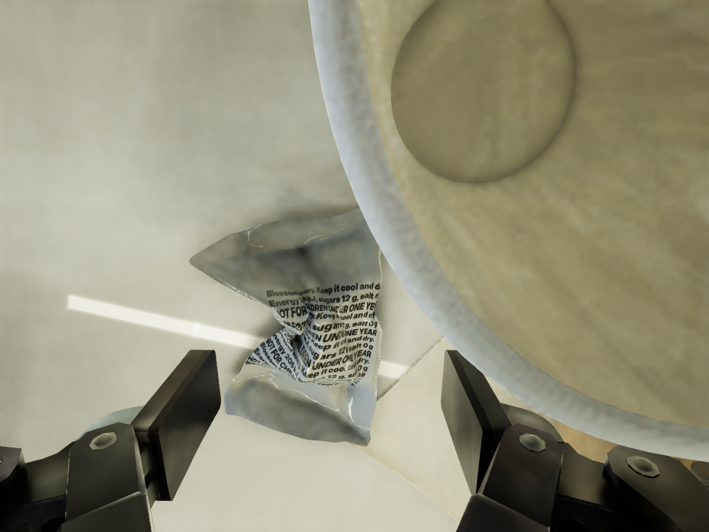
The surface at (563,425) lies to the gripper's right.
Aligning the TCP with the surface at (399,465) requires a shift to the right.
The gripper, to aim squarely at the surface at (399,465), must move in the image down.
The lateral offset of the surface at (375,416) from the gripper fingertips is 1.7 cm to the right.
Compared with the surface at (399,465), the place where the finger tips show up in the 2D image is higher.
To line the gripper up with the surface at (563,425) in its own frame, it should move 9.6 cm to the right and 4.2 cm down.
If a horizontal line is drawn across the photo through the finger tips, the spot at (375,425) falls below it.
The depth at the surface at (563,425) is 16.6 cm.
